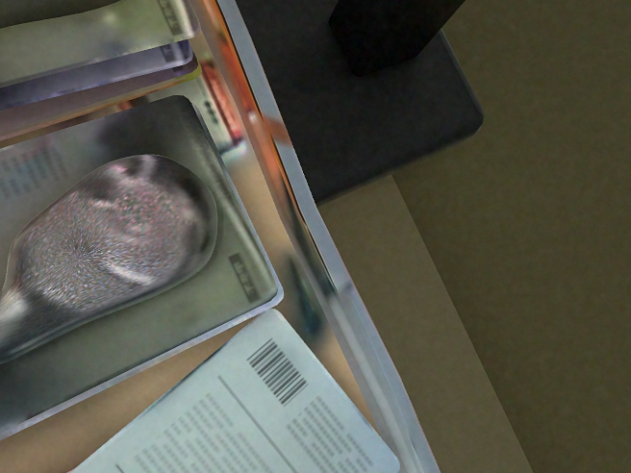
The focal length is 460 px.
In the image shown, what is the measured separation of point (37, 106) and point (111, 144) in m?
0.052

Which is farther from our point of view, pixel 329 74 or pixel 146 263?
pixel 329 74

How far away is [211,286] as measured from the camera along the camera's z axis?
0.550 feet

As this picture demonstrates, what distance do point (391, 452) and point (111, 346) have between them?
118 mm

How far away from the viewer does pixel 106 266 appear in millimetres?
146

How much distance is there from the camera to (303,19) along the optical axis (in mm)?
1016

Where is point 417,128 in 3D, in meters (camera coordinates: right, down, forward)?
(0.230, -0.243, 1.046)

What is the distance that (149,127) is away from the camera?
17.2cm

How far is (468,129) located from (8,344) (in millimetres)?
1095

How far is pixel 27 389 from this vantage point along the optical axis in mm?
147

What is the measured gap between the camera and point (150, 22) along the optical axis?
0.588ft

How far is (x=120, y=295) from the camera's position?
0.482 feet

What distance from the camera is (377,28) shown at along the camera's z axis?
2.894ft

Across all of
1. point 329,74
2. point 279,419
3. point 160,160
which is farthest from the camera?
point 329,74

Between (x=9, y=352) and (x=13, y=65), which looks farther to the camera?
(x=13, y=65)

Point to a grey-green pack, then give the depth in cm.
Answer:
(159,230), 15.3 cm

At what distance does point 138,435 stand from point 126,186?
0.297 ft

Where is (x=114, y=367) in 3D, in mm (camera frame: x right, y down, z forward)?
(-67, 44, 154)
